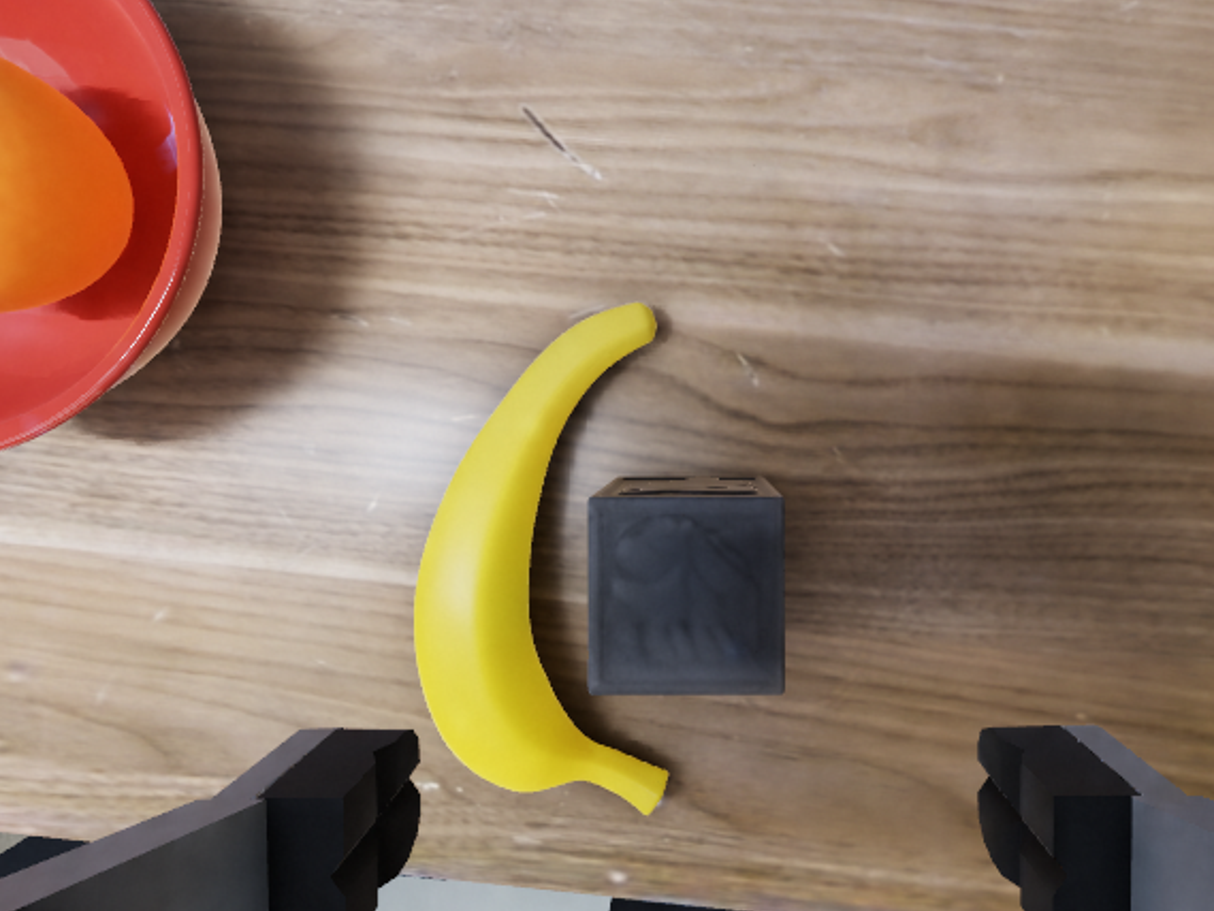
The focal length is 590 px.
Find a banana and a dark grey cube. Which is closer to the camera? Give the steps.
Banana: pixel (470, 675), depth ≈ 18.4 cm
Dark grey cube: pixel (671, 634), depth ≈ 16.3 cm
Depths: 16.3 < 18.4
Answer: dark grey cube
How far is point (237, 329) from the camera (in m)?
0.217
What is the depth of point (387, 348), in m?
0.217
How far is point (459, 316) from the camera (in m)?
0.217
